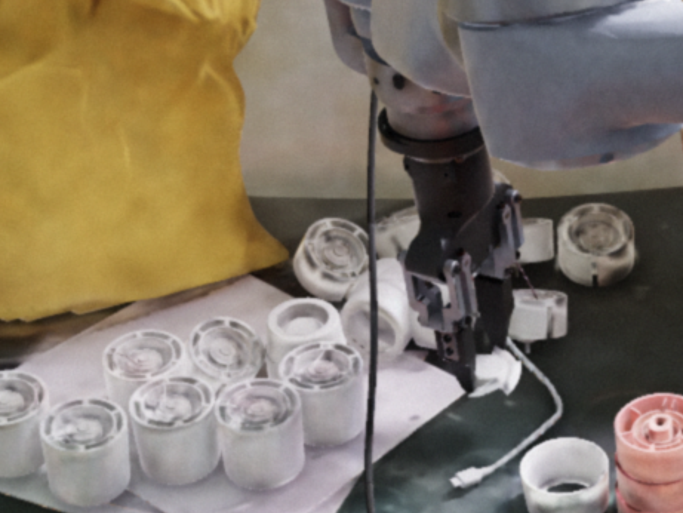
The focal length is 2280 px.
Q: I'd like to know the distance between the white ring at <540, 478> and pixel <465, 103>. Measure in feet. Return JSON.
A: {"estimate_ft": 0.9}
Q: How far is the white ring at <540, 478> from where the picture was taken, in feet? Return JSON.
A: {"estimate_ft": 4.7}
Q: In the actual world, pixel <387, 125> is how far from pixel <151, 137>, in feet? Return JSON.
A: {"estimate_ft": 0.9}
Q: Give me the depth of pixel <151, 137>. Measure in feet. Return JSON.
A: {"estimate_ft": 5.1}
Q: What is the distance between the camera and pixel <40, 94>, in feet? Return JSON.
A: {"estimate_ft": 4.8}
Q: Tell which is farther away: pixel <465, 103> or pixel <313, 288>. Return JSON.
A: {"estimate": "pixel <313, 288>"}
Q: Measure how far pixel <40, 94> and pixel <483, 470> are from each other. Measure in feet. Return JSON.
A: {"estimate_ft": 1.2}
